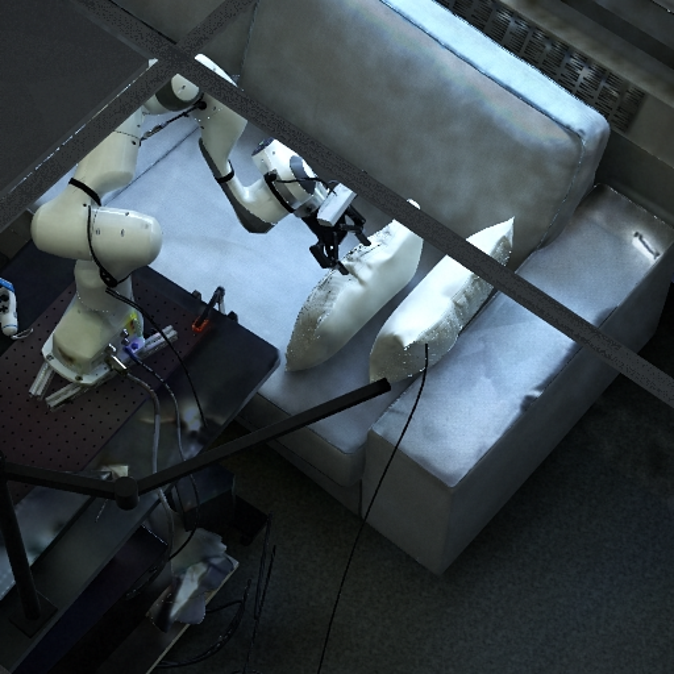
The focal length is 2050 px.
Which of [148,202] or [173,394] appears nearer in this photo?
[173,394]

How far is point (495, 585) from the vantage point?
15.897 ft

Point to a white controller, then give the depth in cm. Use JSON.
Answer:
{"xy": [7, 320], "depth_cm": 430.1}

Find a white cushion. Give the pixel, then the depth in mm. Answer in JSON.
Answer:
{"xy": [394, 254], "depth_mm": 4526}

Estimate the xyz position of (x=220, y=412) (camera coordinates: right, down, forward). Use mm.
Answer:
(-240, 156, 4228)

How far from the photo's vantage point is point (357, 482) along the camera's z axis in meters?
4.728

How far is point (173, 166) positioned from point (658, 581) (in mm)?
1532

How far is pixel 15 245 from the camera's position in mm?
5143

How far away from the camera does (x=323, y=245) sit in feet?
14.553

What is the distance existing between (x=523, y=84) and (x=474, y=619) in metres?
1.246

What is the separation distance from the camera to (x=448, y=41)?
15.316ft

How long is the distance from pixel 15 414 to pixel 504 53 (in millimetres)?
1394

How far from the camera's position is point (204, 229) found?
15.967ft

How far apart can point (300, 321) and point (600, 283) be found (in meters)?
0.707

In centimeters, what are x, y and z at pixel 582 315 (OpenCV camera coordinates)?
(55.7, -4.9, 465.2)

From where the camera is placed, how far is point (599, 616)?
4807 millimetres

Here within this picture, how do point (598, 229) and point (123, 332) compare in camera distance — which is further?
point (598, 229)

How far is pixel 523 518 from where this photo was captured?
4.939 m

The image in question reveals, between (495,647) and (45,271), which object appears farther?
(495,647)
